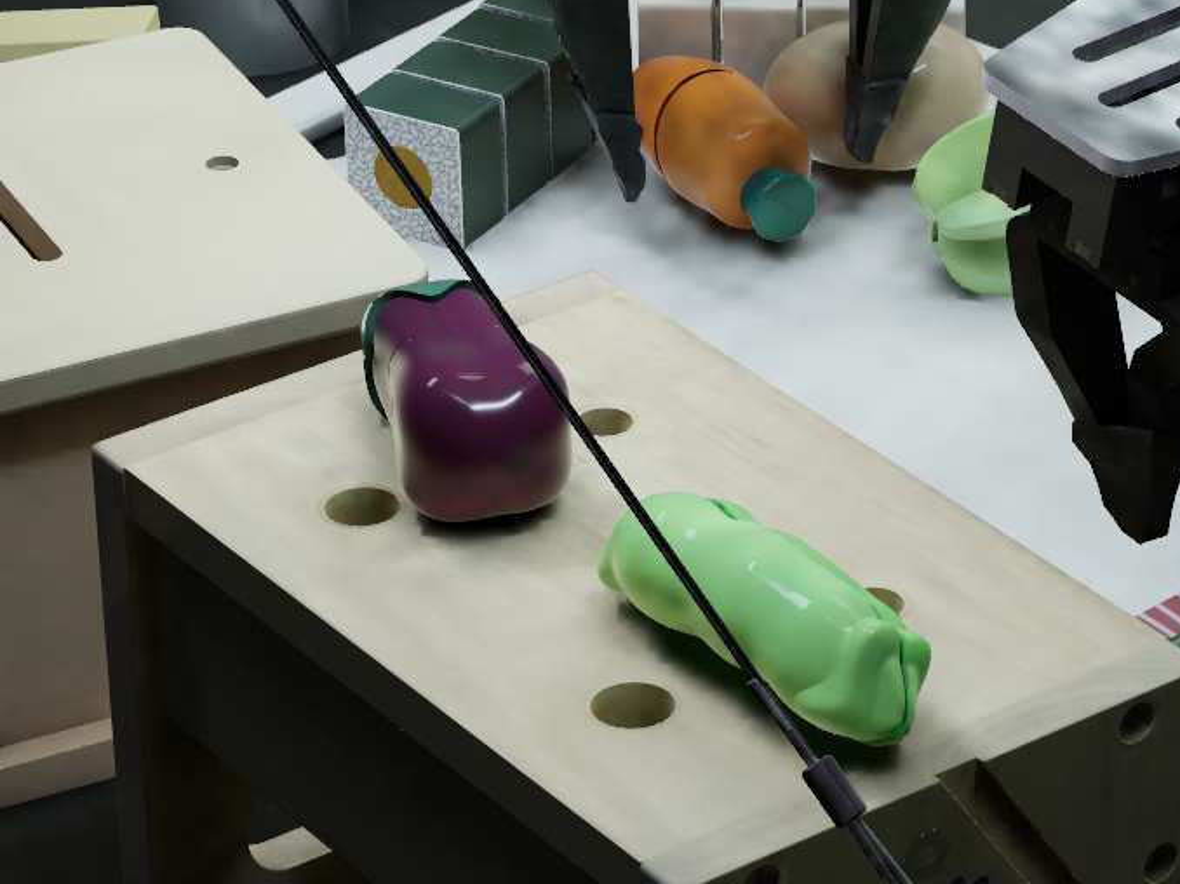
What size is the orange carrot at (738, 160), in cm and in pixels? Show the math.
Actual span ≈ 5.3 cm
Edges: (673, 95), (805, 227)
Span in pixels = √((805 - 673)² + (227 - 95)²) = 187 px
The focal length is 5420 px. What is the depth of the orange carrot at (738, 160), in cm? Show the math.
Depth = focal length · actual span / span in pixels = 5420 · 5.3 / 187 = 153.6 cm
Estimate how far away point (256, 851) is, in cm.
118.5
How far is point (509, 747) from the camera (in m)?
1.02
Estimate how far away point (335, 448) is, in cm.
111.6
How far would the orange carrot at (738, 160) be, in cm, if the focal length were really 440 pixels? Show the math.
Depth = focal length · actual span / span in pixels = 440 · 5.3 / 187 = 12.5 cm
